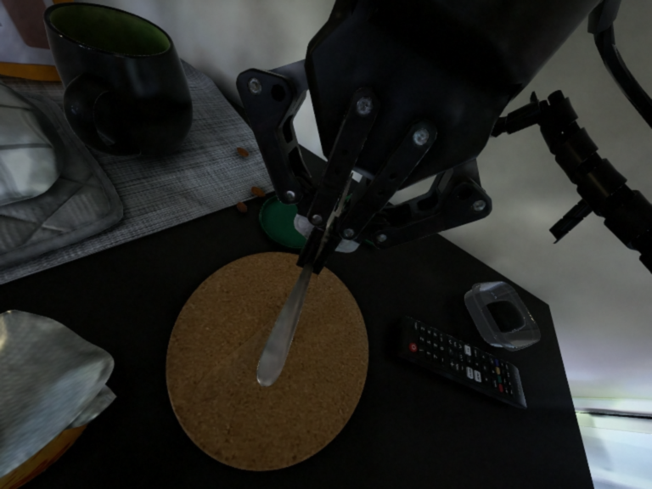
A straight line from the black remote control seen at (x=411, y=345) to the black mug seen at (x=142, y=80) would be 0.364 meters long.
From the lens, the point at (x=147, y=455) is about 0.151 meters away.
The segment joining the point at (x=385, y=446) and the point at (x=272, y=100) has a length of 0.278 meters.
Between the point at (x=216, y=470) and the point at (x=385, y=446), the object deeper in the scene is the point at (x=385, y=446).
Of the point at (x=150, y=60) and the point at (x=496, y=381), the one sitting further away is the point at (x=496, y=381).
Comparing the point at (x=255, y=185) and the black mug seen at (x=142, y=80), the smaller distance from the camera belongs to the black mug seen at (x=142, y=80).
